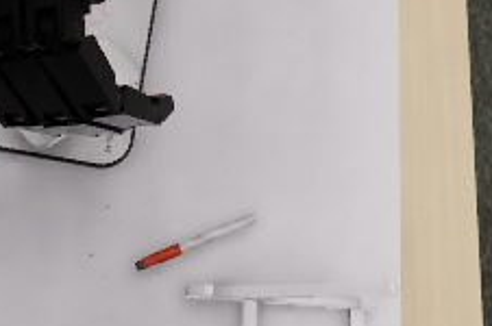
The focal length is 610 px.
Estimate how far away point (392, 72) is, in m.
0.689
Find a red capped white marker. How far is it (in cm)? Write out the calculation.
Position in the image: (242, 222)
Edge pixels: (180, 248), (255, 217)
Size in pixels = sqrt((255 - 180)**2 + (248 - 217)**2) = 81 px
Actual size ~ 7.9 cm
Depth = focal length * actual size / size in pixels = 610 * 7.9 / 81 = 59.5 cm
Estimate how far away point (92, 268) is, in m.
0.551
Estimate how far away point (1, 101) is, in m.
0.428
